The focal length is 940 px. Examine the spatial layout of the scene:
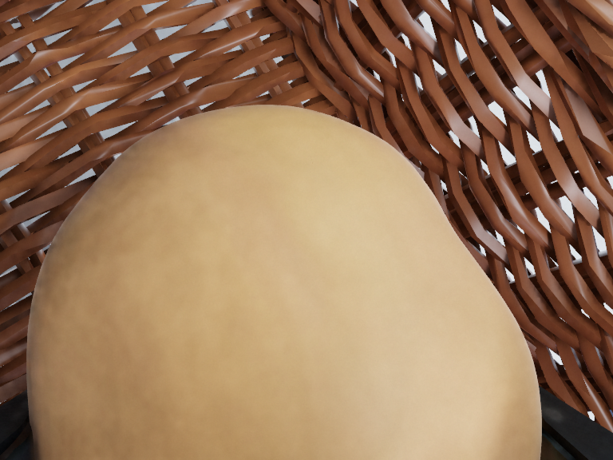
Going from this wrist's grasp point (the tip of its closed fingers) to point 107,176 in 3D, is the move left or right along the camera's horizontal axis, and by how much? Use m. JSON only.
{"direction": "left", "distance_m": 0.020}

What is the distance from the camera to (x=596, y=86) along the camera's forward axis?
5.83 inches

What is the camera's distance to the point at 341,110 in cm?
18.5

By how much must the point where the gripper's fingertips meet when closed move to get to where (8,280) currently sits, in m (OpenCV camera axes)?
(-0.050, -0.018, 0.033)

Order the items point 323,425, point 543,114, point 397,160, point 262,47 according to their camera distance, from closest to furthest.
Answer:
point 323,425
point 397,160
point 543,114
point 262,47

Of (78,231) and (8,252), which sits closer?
(78,231)

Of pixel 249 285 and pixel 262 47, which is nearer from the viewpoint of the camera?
pixel 249 285

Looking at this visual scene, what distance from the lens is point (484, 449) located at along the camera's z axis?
0.100 metres

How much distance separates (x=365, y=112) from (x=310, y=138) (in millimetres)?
75

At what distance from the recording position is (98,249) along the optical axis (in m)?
0.102

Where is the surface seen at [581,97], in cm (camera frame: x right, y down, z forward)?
(4.4, -2.1, 15.1)

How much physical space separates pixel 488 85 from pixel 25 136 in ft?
0.274

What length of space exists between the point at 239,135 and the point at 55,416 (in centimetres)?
3.8

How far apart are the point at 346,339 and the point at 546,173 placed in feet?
0.253

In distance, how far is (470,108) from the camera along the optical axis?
16.2 cm

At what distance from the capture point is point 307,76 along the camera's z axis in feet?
0.606

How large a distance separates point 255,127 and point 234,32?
0.081m

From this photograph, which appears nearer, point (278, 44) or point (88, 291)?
point (88, 291)

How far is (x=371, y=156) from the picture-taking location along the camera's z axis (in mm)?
109

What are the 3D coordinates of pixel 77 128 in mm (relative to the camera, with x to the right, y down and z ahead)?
(-42, -18, 172)

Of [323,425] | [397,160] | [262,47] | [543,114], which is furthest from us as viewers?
[262,47]

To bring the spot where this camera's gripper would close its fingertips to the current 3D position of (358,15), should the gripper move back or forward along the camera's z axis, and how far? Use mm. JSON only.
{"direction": "forward", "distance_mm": 38}

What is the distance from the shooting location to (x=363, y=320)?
9.6 cm

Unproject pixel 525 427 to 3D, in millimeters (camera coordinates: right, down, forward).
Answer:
(25, 22, 105)

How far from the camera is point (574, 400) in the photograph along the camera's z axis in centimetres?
17.2

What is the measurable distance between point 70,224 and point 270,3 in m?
0.090

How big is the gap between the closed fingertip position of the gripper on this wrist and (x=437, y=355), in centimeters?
4.2
